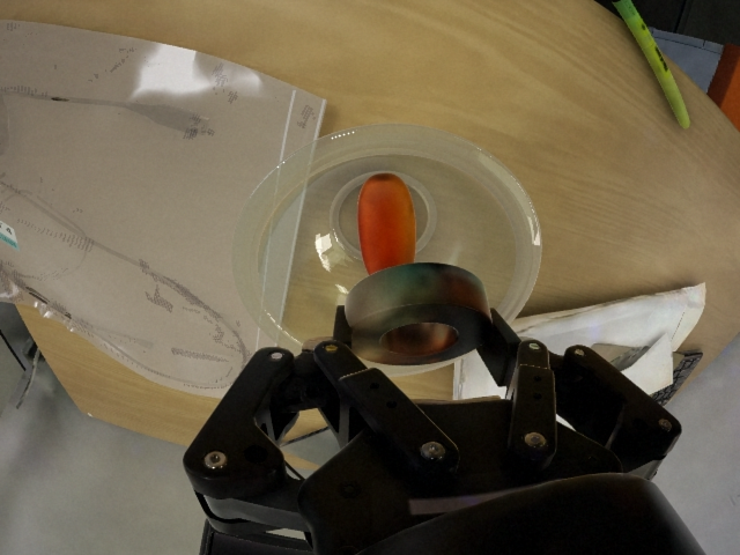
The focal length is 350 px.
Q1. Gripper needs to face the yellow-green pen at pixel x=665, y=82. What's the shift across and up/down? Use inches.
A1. right by 7.7 in, up by 6.1 in

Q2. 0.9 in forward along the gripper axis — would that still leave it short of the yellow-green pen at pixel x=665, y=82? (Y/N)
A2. Y

